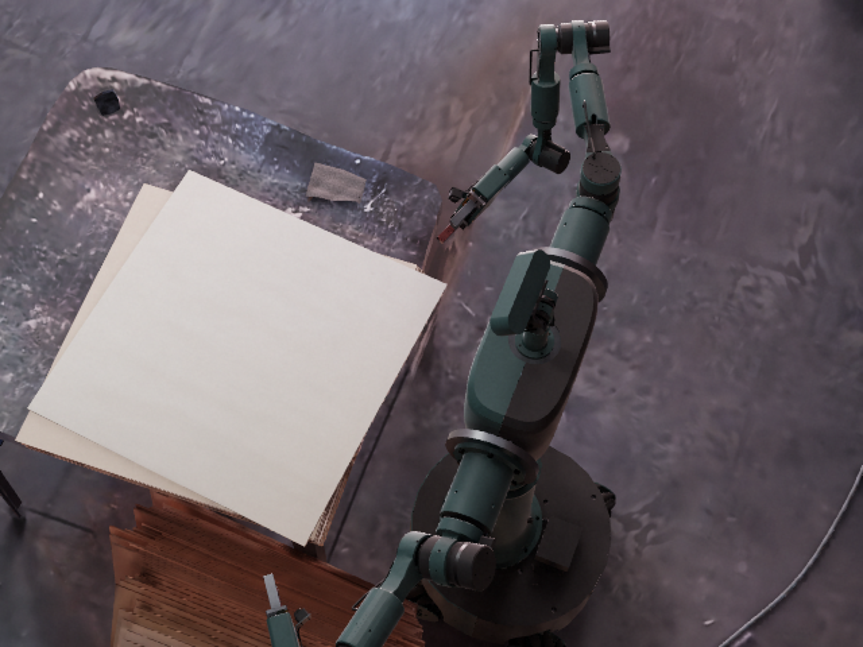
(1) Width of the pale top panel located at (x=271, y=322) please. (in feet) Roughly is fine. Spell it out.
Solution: Two feet.
